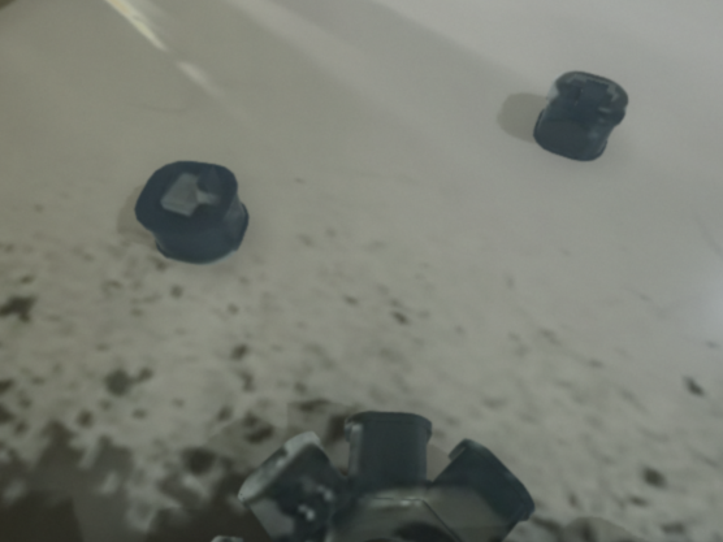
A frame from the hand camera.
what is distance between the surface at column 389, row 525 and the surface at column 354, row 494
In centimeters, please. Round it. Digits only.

1

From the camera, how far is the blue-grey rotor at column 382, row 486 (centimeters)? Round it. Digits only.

11

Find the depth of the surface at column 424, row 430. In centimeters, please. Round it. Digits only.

11

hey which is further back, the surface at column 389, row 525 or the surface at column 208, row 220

surface at column 208, row 220

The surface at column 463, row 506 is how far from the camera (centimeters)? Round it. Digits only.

11

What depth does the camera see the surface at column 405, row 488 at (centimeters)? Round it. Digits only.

11

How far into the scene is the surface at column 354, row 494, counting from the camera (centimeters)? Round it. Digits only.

11

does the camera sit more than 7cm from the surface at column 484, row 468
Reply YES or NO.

YES

